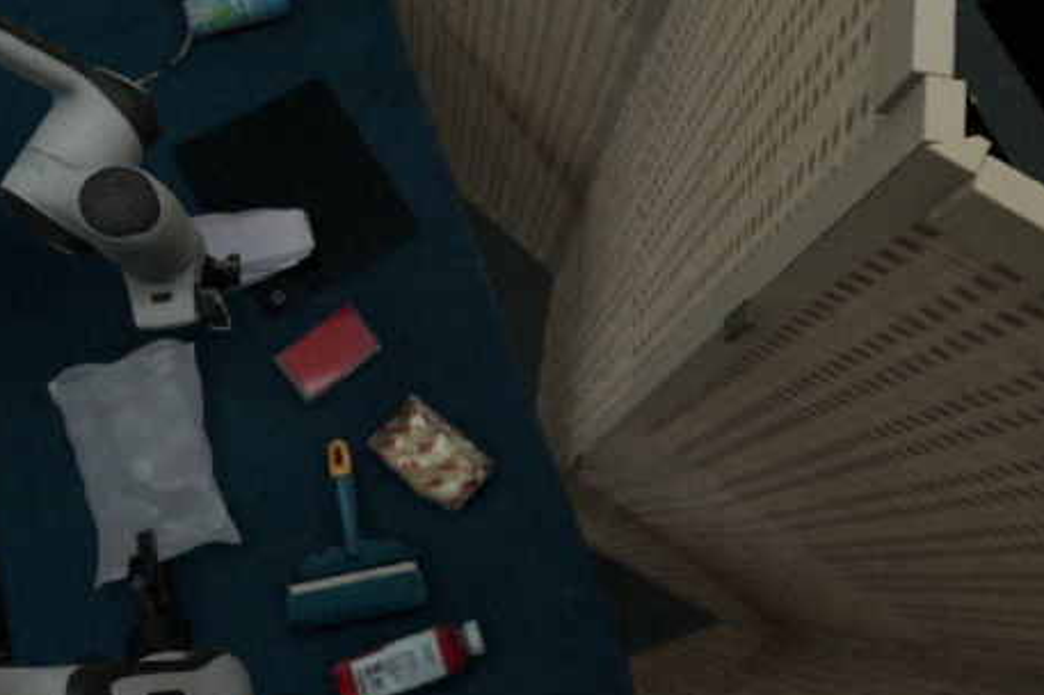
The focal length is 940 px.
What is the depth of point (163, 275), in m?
0.983
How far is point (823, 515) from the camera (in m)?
0.853
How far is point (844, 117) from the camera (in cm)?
44.4
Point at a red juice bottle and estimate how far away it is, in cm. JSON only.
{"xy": [435, 645], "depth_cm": 115.0}
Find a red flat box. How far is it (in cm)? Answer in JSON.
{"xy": [343, 330], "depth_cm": 129.7}
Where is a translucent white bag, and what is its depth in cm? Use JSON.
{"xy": [133, 472], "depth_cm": 116.6}
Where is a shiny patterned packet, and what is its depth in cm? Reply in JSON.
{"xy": [439, 474], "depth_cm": 122.9}
